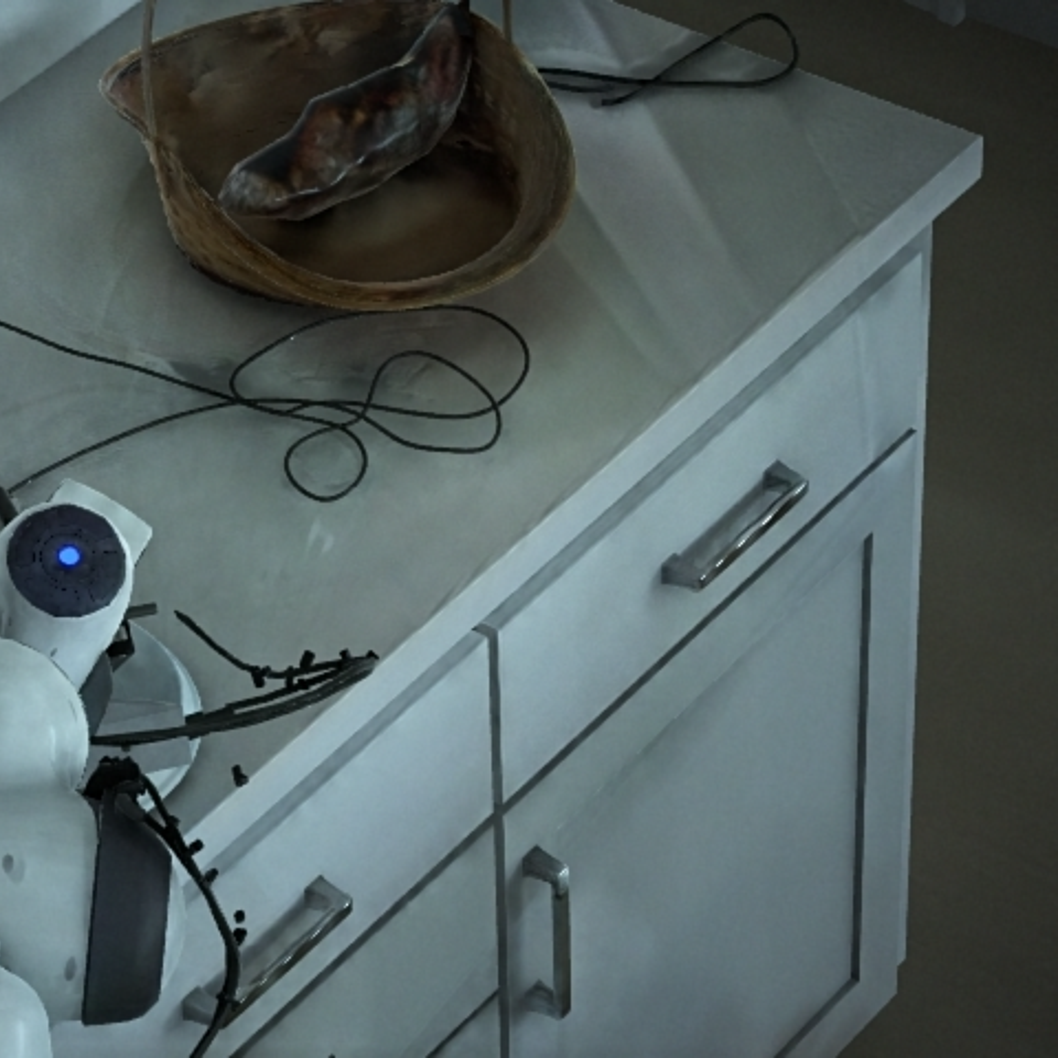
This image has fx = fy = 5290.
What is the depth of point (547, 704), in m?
3.654
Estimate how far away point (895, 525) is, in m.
4.005
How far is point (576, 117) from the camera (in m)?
3.893
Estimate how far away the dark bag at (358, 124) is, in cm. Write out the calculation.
True size ≈ 7.4 cm
Edges: (335, 90), (393, 174)
Size in the image = √((393 − 335)² + (174 − 90)²) = 102 px
Depth = focal length × true size / size in the image = 5290 × 7.4 / 102 = 383.8 cm
